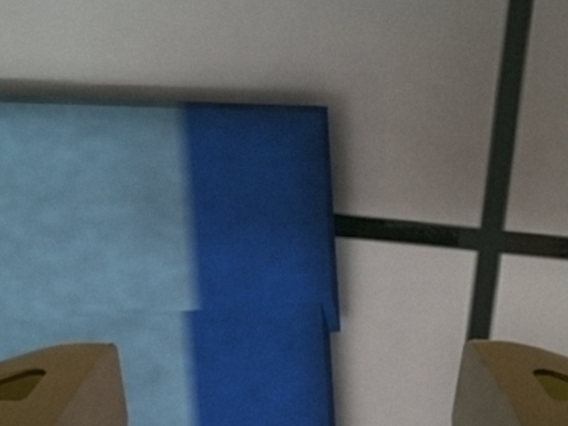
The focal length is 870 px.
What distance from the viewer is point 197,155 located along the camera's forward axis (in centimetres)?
13.5

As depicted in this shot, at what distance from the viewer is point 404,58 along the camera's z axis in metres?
0.139

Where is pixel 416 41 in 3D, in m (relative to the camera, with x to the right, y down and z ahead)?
(0.021, -0.027, 0.139)

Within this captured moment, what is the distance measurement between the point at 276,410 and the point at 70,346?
6.4 cm

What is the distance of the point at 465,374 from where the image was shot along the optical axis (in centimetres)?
8.4

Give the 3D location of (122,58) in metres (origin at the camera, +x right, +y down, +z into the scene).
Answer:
(-0.026, -0.024, 0.139)

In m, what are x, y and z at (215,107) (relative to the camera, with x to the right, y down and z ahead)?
(-0.011, -0.016, 0.135)

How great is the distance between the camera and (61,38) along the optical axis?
0.456 ft

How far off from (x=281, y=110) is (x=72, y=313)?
46 mm

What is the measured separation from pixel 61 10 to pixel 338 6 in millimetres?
44

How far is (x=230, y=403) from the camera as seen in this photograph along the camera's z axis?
0.138 meters

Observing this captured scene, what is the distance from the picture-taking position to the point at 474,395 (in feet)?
0.263

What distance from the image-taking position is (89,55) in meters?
0.139

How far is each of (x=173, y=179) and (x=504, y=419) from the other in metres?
0.077

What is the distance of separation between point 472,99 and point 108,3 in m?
0.060

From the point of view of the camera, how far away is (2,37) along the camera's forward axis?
13.9cm

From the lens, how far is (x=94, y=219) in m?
0.136
